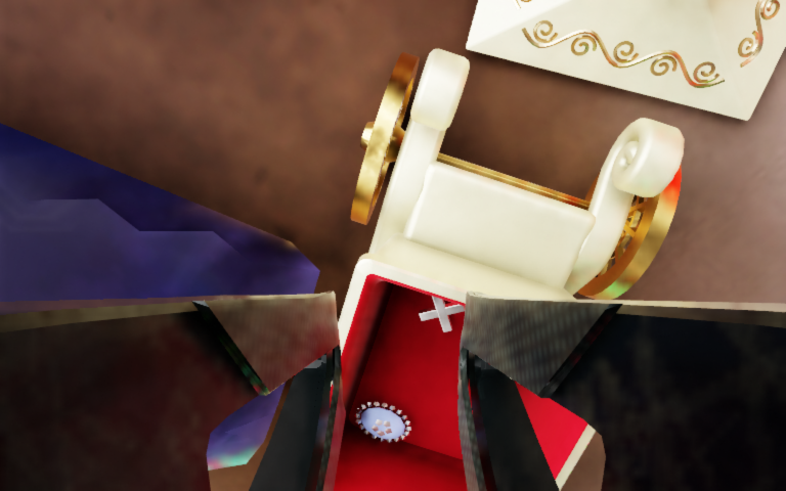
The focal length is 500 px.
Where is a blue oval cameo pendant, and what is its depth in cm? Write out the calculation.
Pixel: (376, 422)
Endpoints: (356, 422), (404, 425)
Size in pixels = √((404 − 356)² + (425 − 422)²) = 48 px
Actual size ≈ 1.6 cm
Depth = focal length × actual size / size in pixels = 500 × 1.6 / 48 = 16.7 cm
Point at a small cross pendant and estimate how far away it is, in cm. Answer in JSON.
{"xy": [438, 310], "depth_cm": 15.1}
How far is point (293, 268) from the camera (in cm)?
15.2
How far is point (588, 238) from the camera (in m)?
0.140
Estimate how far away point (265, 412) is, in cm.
17.6
